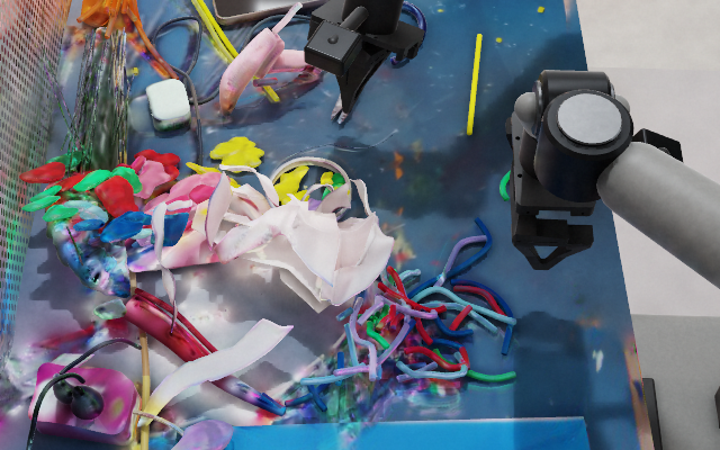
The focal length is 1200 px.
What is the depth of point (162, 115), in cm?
131.2
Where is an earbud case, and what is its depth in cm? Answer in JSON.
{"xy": [173, 117], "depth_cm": 131.1}
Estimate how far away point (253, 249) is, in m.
1.17
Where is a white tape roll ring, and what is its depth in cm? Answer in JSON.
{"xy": [309, 162], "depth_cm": 129.5}
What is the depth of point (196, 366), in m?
1.12
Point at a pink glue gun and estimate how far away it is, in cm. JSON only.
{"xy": [269, 62], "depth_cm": 129.9}
